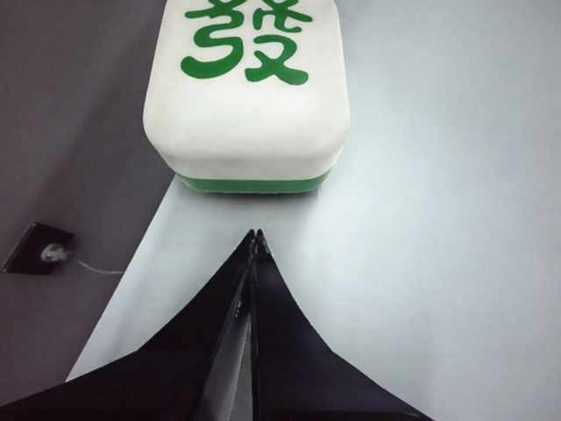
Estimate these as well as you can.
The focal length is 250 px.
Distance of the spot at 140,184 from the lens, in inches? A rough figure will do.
Roughly 25 in.
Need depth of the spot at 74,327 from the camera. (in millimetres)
Roughly 565 mm.
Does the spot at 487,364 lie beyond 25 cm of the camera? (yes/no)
No.
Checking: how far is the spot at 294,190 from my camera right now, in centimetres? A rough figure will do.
Roughly 13 cm.
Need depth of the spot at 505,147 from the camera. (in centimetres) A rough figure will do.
Roughly 16 cm.
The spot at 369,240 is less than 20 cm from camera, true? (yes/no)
Yes.
